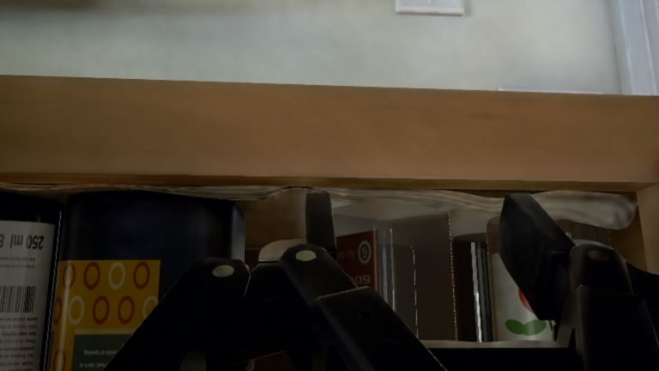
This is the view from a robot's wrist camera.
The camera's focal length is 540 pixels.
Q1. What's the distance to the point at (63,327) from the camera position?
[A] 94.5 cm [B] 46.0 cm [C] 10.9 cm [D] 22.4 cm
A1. D

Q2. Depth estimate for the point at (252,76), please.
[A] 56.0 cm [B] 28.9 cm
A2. A

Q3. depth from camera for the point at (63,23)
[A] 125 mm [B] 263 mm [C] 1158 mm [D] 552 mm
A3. D

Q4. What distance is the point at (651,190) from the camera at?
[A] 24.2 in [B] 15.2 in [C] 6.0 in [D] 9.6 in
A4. D

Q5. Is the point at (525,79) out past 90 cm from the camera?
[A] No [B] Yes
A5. A

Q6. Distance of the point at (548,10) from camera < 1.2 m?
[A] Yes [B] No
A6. A

